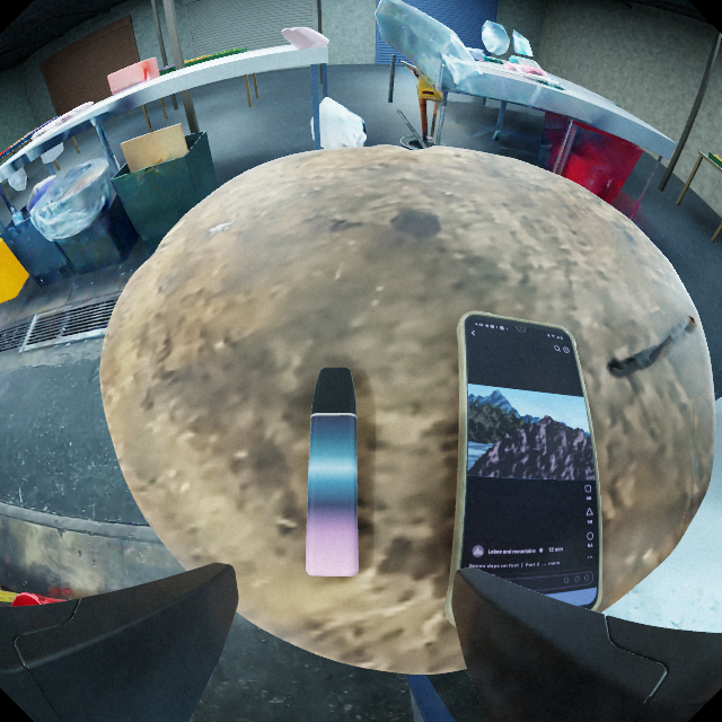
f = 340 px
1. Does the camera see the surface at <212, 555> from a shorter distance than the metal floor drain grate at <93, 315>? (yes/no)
yes
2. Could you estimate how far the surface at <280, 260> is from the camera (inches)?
I'd say 8.9in.
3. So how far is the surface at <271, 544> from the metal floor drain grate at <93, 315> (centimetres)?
Looks like 187.0cm.
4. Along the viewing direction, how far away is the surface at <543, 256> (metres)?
The surface at <543, 256> sits about 0.241m away.
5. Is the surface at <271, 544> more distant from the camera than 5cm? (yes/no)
yes
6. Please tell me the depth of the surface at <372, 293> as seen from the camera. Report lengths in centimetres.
It's 20.7cm away.
